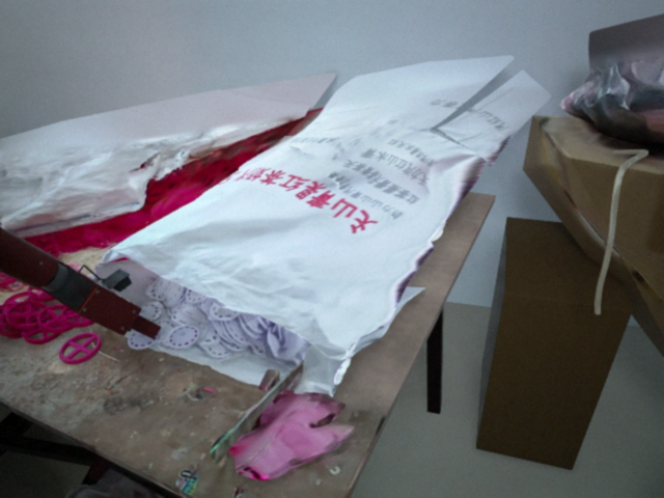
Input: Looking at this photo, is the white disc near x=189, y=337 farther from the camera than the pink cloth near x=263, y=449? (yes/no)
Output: yes
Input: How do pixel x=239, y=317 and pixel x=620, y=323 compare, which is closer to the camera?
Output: pixel x=239, y=317
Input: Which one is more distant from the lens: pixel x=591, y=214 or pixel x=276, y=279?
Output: pixel x=591, y=214
